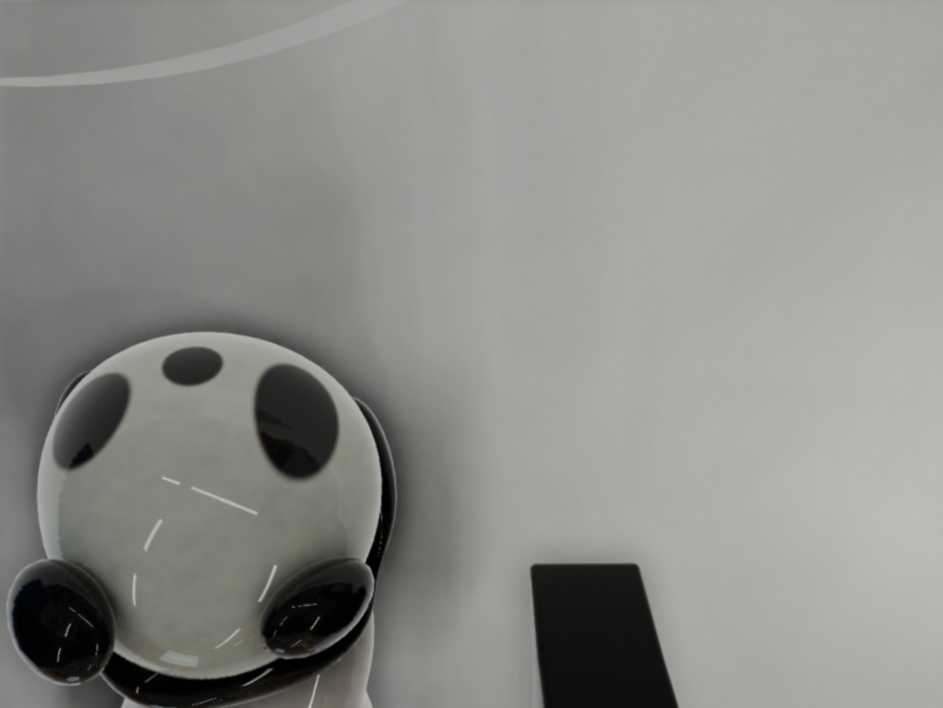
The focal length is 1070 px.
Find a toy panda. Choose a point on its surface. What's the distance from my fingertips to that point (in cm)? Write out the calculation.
Where the fingertips would meet: pixel (165, 653), depth ~ 7.5 cm
Toy panda: pixel (236, 595), depth ~ 6.1 cm
Forward = object depth - fingertip depth = 6.1 - 7.5 = -1.4 cm
Right of the fingertips ~ 0.8 cm
Down from the fingertips ~ -0.7 cm
Total distance = sqrt(forward**2 + right**2 + down**2) = sqrt((-1.4)**2 + 0.8**2 + (-0.7)**2) = 1.8 cm
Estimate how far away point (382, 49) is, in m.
0.072
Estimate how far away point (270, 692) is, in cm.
7.2
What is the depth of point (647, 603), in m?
0.063
